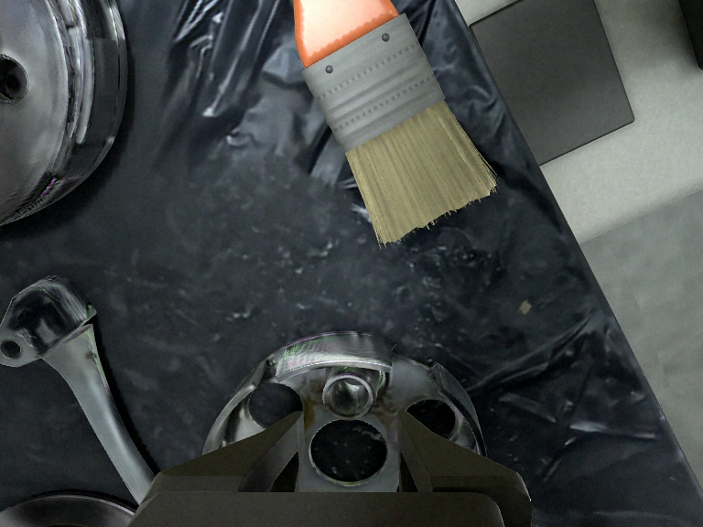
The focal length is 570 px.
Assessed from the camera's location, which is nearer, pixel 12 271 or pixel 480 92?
pixel 480 92

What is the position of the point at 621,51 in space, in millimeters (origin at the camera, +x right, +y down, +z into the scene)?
(337, -264, 703)

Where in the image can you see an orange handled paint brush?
[429, 176]

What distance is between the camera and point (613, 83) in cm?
70.7

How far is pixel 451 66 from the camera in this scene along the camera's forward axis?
0.19m

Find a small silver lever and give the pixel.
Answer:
(25, 324)

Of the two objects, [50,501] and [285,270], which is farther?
[50,501]

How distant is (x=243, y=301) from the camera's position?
0.22 metres

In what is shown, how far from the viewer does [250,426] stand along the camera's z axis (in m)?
0.23

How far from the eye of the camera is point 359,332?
21.9cm

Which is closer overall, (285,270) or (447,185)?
(447,185)

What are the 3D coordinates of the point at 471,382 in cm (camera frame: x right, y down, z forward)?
(4.8, 4.7, 22.5)

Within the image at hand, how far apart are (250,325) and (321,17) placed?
0.11m

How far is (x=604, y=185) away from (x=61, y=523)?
71.8 cm

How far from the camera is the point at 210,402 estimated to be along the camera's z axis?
23.2 centimetres

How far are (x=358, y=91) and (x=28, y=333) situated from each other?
14.7 centimetres

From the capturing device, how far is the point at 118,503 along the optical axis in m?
0.24

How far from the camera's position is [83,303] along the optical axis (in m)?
0.22

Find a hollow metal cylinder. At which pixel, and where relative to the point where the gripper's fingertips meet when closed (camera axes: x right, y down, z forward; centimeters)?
[336,392], offset (-0.5, -0.7, 2.0)

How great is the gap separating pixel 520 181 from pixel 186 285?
128mm
